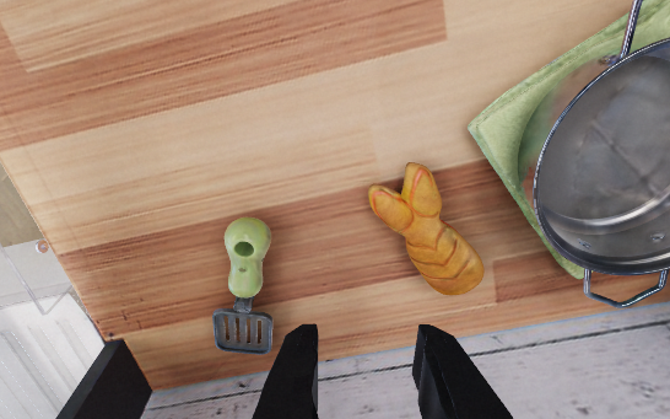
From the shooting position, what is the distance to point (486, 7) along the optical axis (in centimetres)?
16.3

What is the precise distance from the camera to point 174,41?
0.17m

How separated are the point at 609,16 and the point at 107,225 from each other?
25.9cm

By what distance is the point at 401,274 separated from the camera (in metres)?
0.23

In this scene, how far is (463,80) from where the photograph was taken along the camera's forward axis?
0.581ft

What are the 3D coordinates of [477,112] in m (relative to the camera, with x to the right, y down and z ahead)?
(0.066, -0.047, 0.184)

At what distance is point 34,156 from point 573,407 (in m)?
0.29

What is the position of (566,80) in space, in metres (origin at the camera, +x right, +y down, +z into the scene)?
(0.095, -0.055, 0.163)

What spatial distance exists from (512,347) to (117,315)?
9.05 inches

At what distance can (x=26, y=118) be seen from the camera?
0.587ft

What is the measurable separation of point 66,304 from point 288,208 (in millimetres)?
145

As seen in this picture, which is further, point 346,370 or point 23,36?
point 346,370

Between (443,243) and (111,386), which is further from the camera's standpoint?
(111,386)

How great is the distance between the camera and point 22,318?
23.2cm

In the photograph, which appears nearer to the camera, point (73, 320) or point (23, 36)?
point (23, 36)

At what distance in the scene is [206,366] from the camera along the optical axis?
254 mm

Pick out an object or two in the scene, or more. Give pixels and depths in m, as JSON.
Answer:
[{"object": "silver metal container", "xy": [663, 189], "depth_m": 0.197}]

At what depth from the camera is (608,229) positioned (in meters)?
0.20
